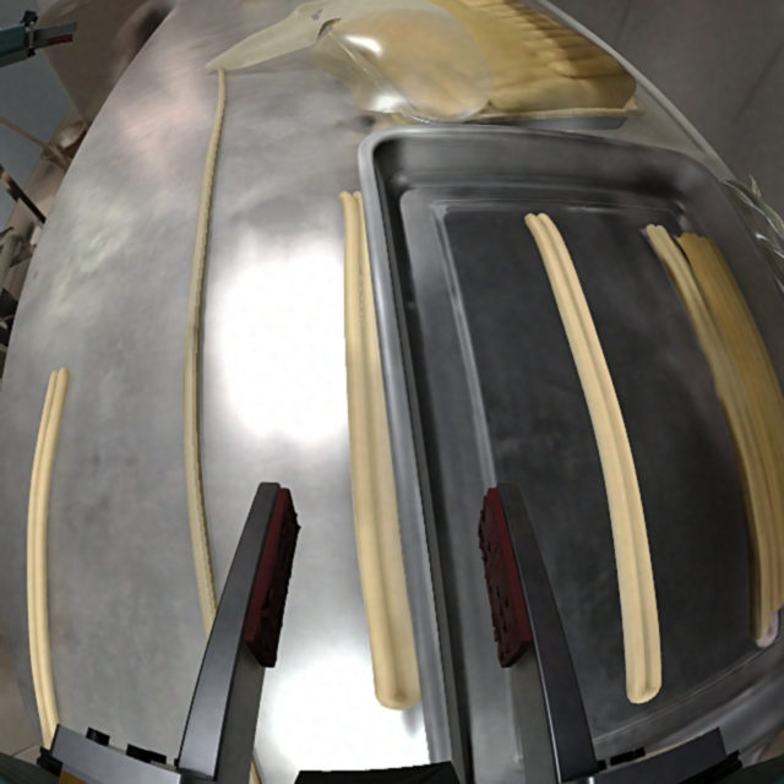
* **the folded dough strand seen at <560, 272> L-R distance from jaws:** 11.6 centimeters to the right.
* **the long pale dough strand seen at <201, 555> lateral side vs the fingertips:** Left.
* **the point at <478, 212> side-to-side offset from the fingertips:** 6.6 centimeters to the right.
* **camera-to-long pale dough strand seen at <201, 555> distance:** 19.5 centimeters.
* **lateral correction for the point at <562, 444>:** Right.
